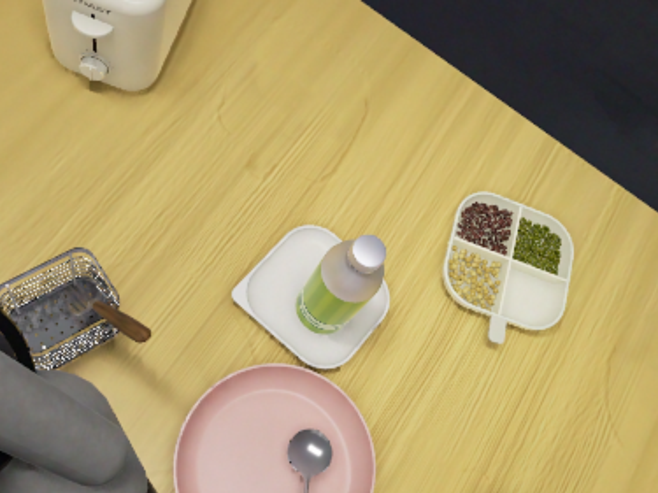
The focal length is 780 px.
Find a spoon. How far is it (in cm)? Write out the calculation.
Pixel: (300, 451)
Edge pixels: (294, 469), (331, 459)
Size in the image = sqrt((331 - 294)^2 + (469 - 459)^2) = 38 px
Physical size ≈ 4.0 cm
Depth = focal length * physical size / size in the image = 780 * 4.0 / 38 = 82.1 cm
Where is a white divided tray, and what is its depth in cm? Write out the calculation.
Pixel: (534, 302)
Edge pixels: (445, 256), (568, 286)
Size in the image = sqrt((568 - 445)^2 + (286 - 256)^2) = 127 px
Physical size ≈ 15.4 cm
Depth = focal length * physical size / size in the image = 780 * 15.4 / 127 = 94.6 cm
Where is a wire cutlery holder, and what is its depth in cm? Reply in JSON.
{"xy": [97, 341], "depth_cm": 77.8}
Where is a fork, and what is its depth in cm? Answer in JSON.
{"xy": [135, 327], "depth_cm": 63.0}
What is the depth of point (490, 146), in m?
0.998
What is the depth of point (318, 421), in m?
0.811
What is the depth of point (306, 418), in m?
0.809
